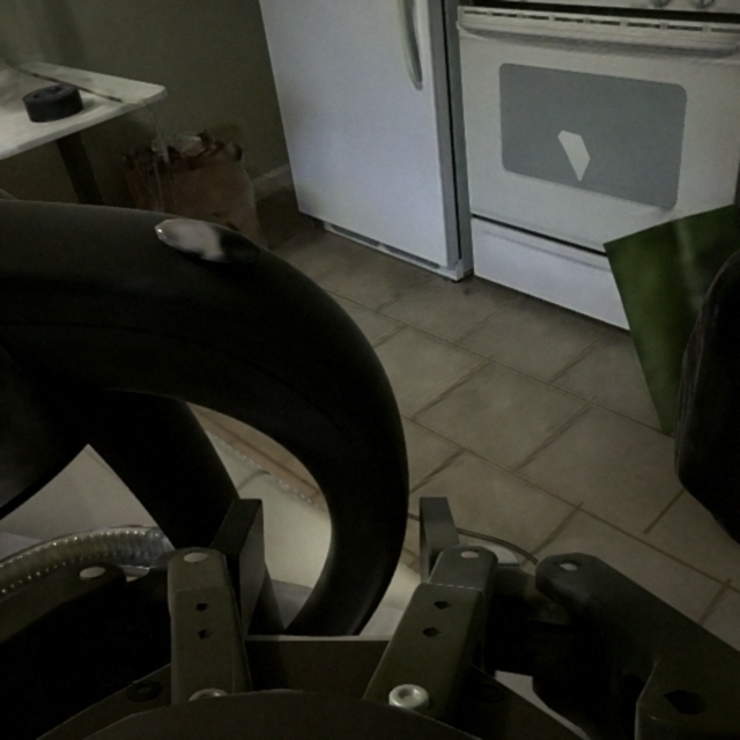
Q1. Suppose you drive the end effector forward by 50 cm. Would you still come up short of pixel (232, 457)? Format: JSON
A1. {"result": false}

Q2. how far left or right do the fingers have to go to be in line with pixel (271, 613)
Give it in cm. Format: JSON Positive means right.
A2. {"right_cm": -2.4}

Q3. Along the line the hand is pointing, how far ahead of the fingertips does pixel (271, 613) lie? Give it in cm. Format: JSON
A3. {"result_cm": 4.0}

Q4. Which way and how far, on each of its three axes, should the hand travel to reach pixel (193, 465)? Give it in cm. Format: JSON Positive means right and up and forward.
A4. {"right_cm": -4.0, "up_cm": 1.5, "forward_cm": 1.0}

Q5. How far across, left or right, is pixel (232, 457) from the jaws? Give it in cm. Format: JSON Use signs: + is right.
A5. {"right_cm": -6.6}

